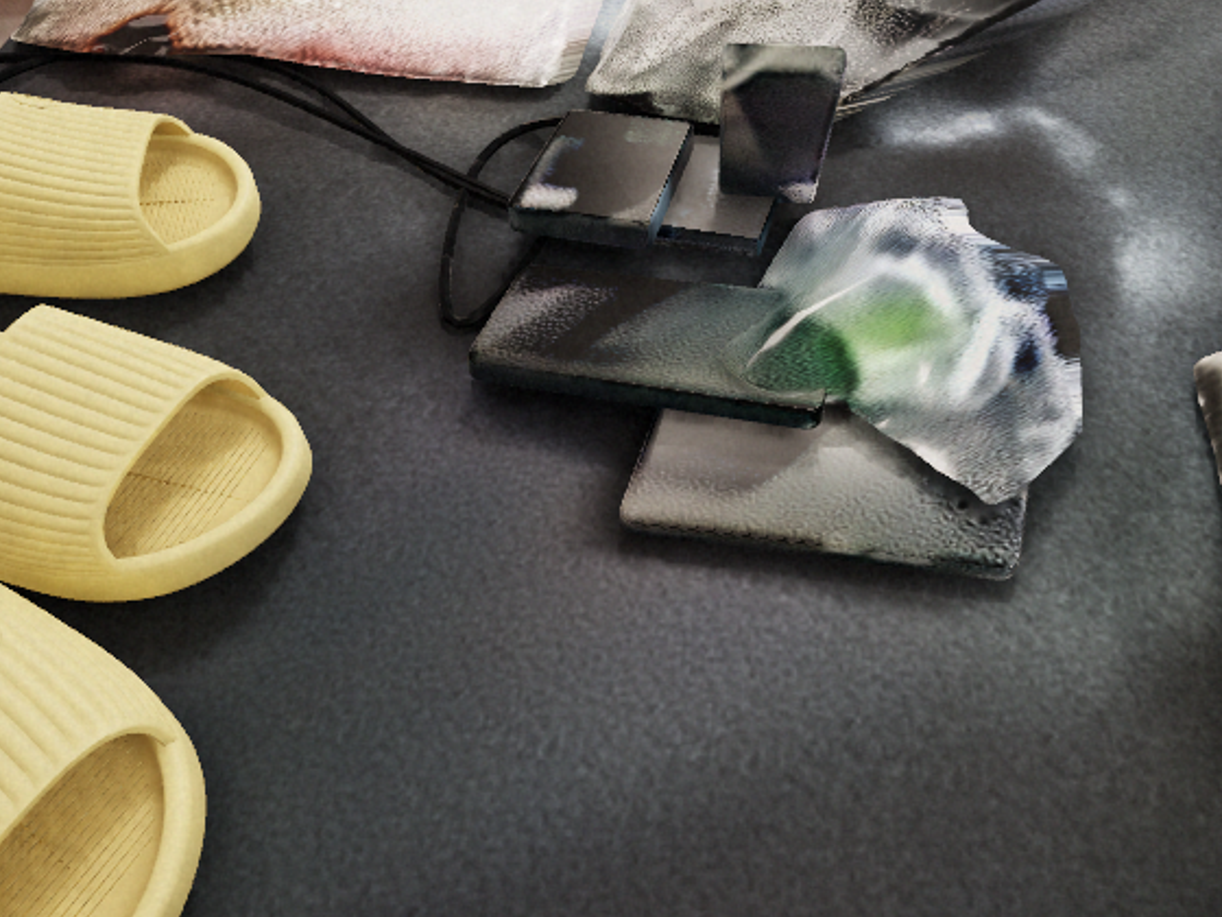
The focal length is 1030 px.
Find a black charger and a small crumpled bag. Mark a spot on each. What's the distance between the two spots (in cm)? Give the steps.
Black charger: pixel (605, 188), depth ≈ 52.9 cm
Small crumpled bag: pixel (935, 287), depth ≈ 49.9 cm
Difference in the image plane ≈ 17.0 cm
Depth difference = 52.9 - 49.9 = 3.0 cm
Straight-line distance = √(difference in the image plane² + depth difference²) = √(17.0² + 3.0²) = 17.3 cm
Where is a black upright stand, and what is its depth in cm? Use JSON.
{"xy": [793, 121], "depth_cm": 47.2}
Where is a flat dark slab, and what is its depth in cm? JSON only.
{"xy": [644, 339], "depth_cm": 47.8}
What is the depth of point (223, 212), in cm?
52.6
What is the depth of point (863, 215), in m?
0.55
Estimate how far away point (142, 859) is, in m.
0.33
